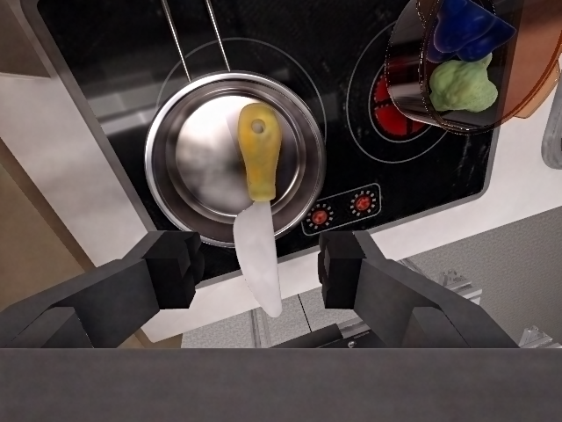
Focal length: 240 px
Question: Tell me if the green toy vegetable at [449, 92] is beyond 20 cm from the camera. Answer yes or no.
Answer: no

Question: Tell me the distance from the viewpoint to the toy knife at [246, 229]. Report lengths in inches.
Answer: about 5.9 in

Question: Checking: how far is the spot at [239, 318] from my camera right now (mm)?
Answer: about 1145 mm

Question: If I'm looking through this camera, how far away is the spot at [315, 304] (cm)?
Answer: about 121.4 cm

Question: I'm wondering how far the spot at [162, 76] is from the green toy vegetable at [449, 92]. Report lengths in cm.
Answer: about 16.5 cm

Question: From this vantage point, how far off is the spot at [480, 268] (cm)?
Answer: about 137.4 cm

